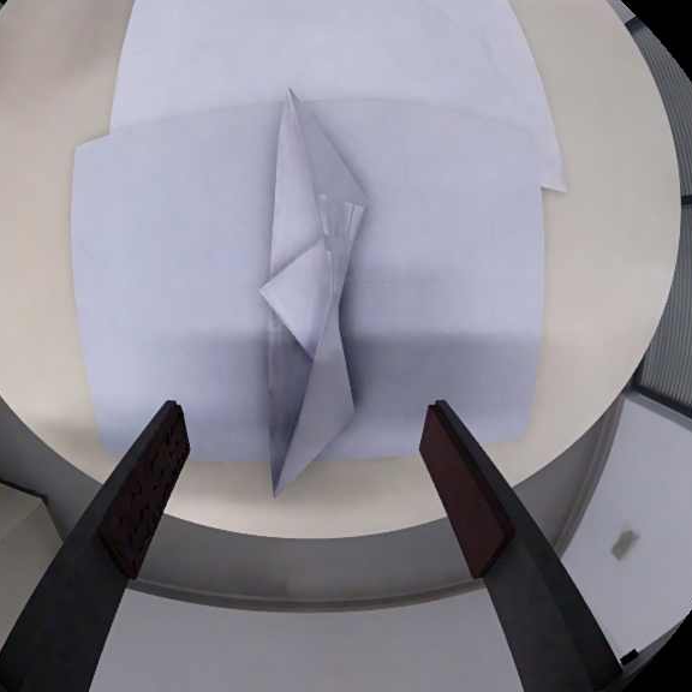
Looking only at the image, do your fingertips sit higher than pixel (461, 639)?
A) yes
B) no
A
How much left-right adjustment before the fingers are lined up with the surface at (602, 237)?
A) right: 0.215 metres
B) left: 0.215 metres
A
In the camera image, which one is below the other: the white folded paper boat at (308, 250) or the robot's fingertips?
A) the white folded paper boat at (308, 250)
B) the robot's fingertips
B
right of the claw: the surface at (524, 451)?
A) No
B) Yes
B
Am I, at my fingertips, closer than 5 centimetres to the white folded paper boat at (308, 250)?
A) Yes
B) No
B
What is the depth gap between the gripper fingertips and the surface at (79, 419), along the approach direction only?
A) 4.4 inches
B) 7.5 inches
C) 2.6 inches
C
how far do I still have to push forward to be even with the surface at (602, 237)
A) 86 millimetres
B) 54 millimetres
A
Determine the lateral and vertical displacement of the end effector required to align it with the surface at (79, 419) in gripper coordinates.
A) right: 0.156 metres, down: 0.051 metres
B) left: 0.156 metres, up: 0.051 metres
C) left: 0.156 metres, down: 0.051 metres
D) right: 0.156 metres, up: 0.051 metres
C
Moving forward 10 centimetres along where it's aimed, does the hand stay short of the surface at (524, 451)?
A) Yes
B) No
B
